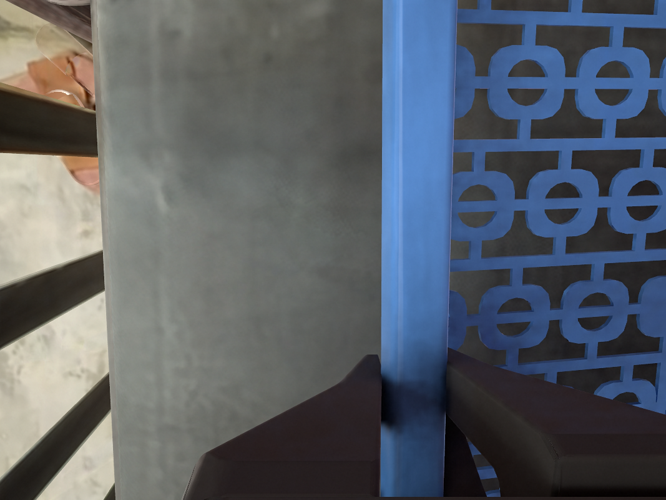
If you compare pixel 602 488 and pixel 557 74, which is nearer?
pixel 602 488

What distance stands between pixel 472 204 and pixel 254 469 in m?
0.115

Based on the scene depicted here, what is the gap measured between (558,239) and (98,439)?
1.087 meters

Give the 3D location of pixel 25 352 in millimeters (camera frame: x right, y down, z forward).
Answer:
(-534, 177, 1062)

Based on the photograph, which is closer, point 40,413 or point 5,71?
point 5,71

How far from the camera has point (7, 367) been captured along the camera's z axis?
106.5 centimetres

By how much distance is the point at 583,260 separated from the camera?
6.65 inches

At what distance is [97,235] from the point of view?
1.034m

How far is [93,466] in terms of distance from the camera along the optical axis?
3.570ft

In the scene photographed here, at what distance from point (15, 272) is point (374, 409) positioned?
1.107 m

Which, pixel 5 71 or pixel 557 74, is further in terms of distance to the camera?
pixel 5 71

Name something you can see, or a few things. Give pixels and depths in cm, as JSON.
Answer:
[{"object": "blue plastic tray", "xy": [413, 445], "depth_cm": 10.5}]

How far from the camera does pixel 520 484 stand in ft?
0.221

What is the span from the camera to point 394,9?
0.091 m

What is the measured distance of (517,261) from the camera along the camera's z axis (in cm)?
16.6

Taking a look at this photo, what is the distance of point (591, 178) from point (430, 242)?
0.289 ft

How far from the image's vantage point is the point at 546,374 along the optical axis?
175 millimetres

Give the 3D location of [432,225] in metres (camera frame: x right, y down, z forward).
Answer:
(0.016, -0.004, 0.098)
